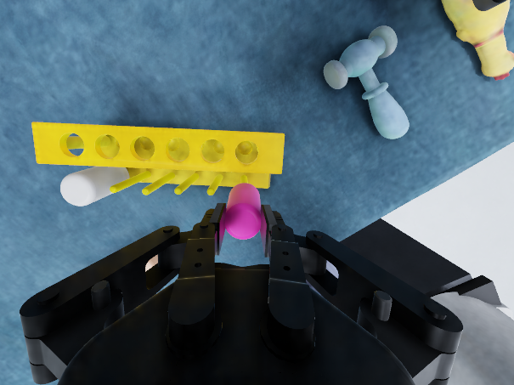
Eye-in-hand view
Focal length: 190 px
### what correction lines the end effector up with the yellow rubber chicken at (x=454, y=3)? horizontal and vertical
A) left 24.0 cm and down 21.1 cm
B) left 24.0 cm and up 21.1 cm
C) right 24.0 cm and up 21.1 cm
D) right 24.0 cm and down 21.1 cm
C)

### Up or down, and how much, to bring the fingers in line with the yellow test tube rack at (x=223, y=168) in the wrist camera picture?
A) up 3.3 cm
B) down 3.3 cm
A)

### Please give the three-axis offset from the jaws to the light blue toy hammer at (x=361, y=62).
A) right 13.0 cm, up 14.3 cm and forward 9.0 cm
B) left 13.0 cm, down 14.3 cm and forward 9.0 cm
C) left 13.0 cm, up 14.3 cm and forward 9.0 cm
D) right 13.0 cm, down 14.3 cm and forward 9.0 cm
A)

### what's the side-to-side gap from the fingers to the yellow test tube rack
left 1.8 cm

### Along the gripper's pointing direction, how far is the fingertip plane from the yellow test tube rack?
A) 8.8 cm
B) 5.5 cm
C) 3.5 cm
C)

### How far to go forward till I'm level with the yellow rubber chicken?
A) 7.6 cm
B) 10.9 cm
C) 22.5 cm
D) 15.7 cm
B)

